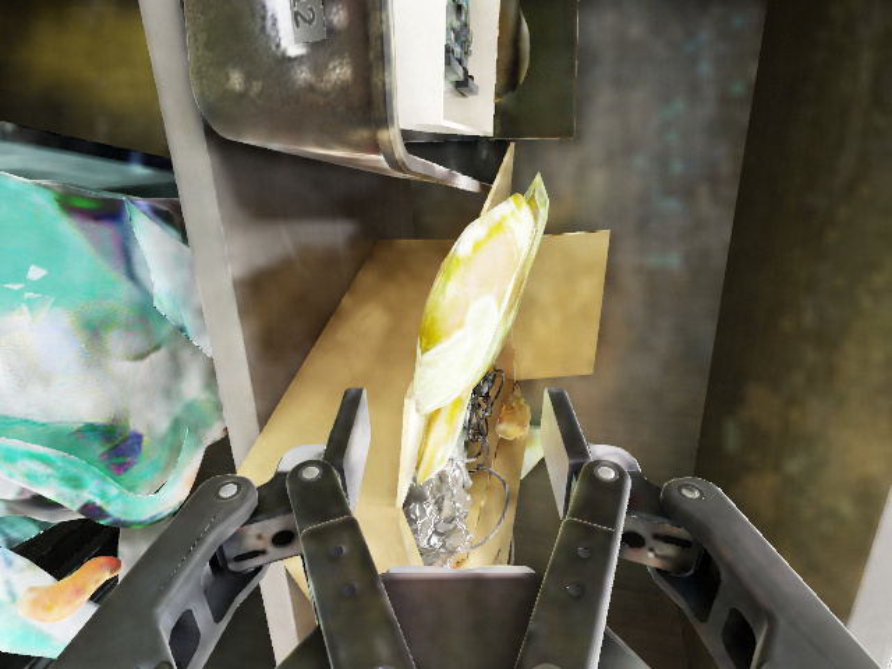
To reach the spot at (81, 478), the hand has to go left.
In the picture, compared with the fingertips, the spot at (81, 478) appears lower.
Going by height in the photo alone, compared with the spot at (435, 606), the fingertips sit higher.
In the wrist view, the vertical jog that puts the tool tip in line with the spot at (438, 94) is 9cm up.
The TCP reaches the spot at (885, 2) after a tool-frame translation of 24cm to the right, 14cm up and 19cm forward.
